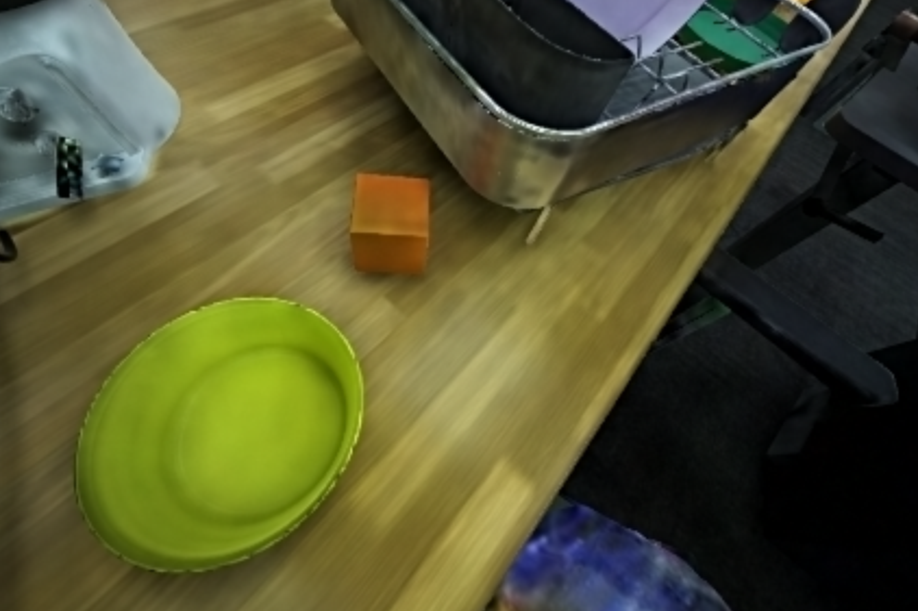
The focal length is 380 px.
the orange block grip opening ... 5.1 centimetres
lens-to-yellow green container distance ... 21.2 centimetres
